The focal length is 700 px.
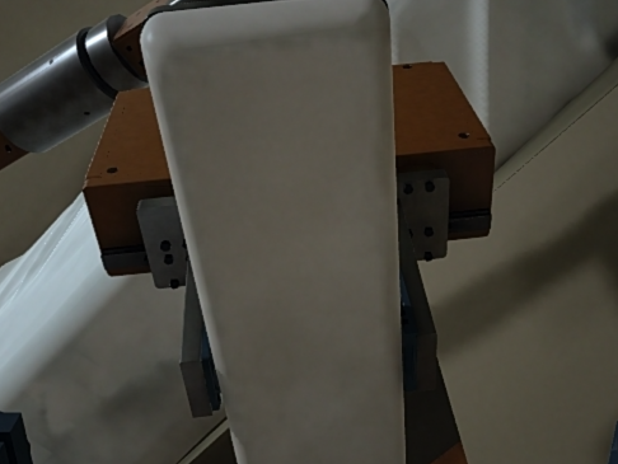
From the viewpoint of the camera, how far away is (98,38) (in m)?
0.45

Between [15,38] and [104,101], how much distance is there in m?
1.17

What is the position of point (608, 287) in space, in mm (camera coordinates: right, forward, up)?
(196, 454, -36)

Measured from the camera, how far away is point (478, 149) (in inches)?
10.43

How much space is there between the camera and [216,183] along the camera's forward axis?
163 mm

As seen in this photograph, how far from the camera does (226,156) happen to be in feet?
0.52

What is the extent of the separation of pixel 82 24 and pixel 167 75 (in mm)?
1456

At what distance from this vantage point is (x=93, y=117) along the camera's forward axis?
48.5cm

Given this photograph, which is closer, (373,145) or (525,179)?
(373,145)

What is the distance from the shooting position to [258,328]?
19.0cm

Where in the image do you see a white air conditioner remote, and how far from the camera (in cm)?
[315,394], 20.6 cm

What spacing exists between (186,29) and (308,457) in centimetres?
13.8

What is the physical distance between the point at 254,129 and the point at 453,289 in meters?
0.46

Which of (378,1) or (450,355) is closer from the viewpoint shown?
(378,1)

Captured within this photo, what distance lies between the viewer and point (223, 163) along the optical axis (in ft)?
0.53

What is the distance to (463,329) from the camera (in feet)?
1.79

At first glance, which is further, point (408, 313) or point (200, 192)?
point (408, 313)

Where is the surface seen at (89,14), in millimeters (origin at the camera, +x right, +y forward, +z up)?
(-460, 1463, 457)
